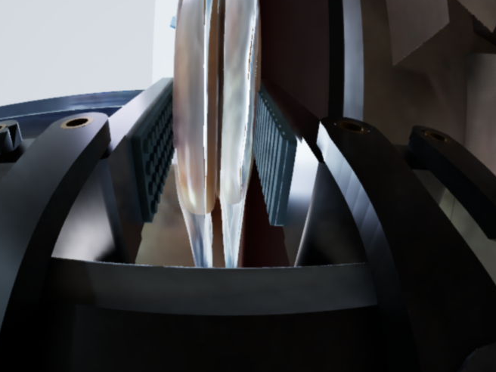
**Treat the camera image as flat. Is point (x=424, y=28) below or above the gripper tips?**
Point (x=424, y=28) appears above the gripper tips in the camera image.

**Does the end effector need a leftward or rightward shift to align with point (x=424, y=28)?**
To line up with point (x=424, y=28), the gripper must shift right.

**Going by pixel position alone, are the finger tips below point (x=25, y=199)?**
No.

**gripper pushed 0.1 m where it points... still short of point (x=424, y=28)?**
yes

